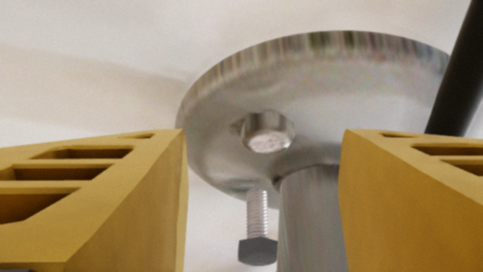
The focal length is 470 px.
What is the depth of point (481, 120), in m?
0.100
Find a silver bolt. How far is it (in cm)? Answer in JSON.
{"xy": [275, 132], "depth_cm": 9.6}
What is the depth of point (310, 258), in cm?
9.6
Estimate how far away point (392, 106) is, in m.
0.093
